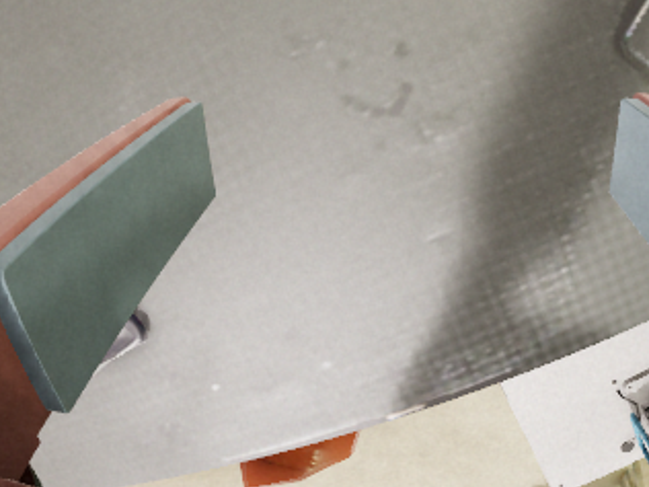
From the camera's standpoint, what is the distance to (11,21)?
0.24 m

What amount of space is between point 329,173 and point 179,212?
0.15m

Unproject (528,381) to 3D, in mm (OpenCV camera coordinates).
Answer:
(335, 235, 830)

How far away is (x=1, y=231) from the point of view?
52mm

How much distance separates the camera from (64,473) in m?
0.33

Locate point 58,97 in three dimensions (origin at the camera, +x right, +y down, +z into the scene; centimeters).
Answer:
(-13.8, -7.0, 24.4)

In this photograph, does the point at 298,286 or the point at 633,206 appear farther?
the point at 298,286

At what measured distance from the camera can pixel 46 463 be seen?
0.33 m

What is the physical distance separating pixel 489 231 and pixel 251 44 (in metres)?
0.13

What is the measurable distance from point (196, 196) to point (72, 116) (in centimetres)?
19.1

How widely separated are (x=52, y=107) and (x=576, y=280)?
0.27 meters

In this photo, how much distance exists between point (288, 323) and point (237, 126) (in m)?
0.10

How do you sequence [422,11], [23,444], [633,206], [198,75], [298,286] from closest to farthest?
[23,444] < [633,206] < [422,11] < [198,75] < [298,286]

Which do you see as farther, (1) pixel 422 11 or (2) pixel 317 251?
(2) pixel 317 251

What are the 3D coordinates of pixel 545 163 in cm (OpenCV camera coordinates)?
(9.5, -3.5, 21.6)

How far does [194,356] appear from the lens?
276 mm

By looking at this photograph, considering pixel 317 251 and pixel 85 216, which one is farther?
pixel 317 251

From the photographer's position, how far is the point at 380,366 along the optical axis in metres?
0.26

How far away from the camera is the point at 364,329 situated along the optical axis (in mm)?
255

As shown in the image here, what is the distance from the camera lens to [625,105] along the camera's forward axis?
3.22 inches

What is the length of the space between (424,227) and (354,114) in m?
0.06

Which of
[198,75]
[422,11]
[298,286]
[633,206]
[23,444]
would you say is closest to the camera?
[23,444]

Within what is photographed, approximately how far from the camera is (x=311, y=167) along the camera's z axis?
23.4 cm
